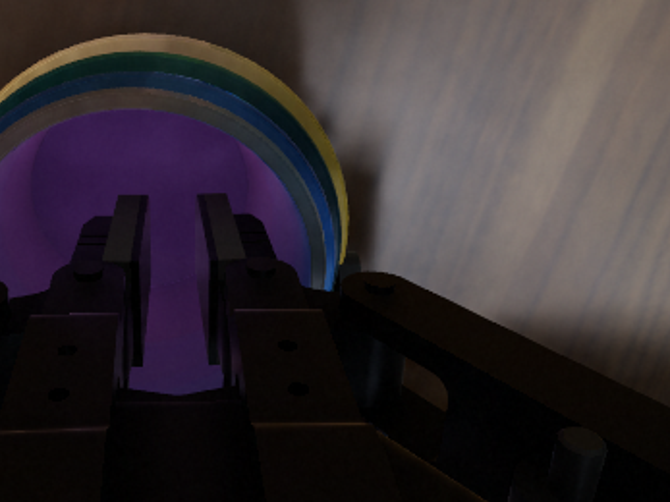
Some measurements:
Q1. How far from the camera would you say the point at (528,419) is? Answer in a sentence.
A1. I'd estimate 9.6 centimetres.

Q2. Compared with the blue cup located at (224,97), is the point at (593,441) closer to the camera? Reply YES or NO.
A2. YES

Q3. Depth of the point at (410,149) from the viewer? Answer in a sentence.
A3. It's 20.4 centimetres away.

Q4. If I drew a straight line from the blue cup located at (224,97) to the point at (387,219), how long would it be? Tell me briefly.
A4. Somewhere around 9.4 centimetres.

Q5. Let me know the depth of the point at (387,219). Tell me briefly.
A5. Roughly 21.1 centimetres from the viewpoint.

Q6. Camera distance of the point at (223,466)? Tell me briefly.
A6. Somewhere near 7.8 centimetres.

Q7. Which is nearest the camera out of the point at (120,215) and the point at (609,116)? Tell me briefly.
A7. The point at (120,215), I think.

